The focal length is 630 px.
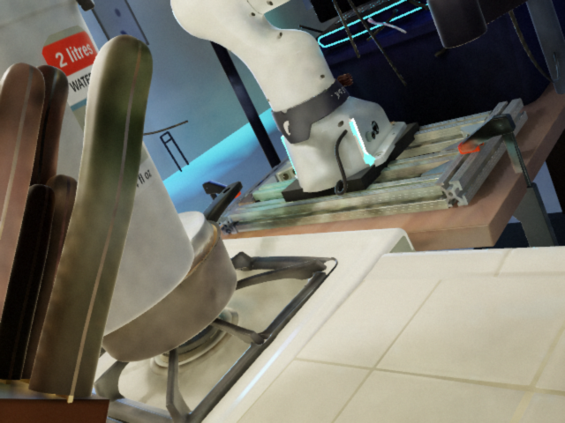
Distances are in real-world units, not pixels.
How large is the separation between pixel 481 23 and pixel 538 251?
186mm

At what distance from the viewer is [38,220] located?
10.28 inches

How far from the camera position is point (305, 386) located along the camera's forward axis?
0.456 m

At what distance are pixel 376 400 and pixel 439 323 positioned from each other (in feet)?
0.261

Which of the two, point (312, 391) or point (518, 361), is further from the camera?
point (312, 391)

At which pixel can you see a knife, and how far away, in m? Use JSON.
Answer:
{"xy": [62, 358], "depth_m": 0.223}

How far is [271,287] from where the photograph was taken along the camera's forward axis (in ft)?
2.170

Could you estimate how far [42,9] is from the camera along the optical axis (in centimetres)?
34.0

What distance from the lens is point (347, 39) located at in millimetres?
1222

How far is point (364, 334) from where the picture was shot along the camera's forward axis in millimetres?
483

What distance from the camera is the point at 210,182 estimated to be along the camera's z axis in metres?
1.251

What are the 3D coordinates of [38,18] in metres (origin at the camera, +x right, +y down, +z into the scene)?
(-0.130, -0.103, 0.339)

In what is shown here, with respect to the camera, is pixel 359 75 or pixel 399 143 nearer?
pixel 399 143

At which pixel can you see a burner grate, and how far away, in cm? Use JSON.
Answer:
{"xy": [107, 385], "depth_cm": 57.7}

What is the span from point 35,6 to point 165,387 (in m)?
0.376

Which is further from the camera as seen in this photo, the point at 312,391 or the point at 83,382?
the point at 312,391

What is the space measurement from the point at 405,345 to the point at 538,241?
54.5 centimetres

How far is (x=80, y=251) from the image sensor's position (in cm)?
23.1

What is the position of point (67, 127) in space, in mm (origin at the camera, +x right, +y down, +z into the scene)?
(-118, -46, 347)
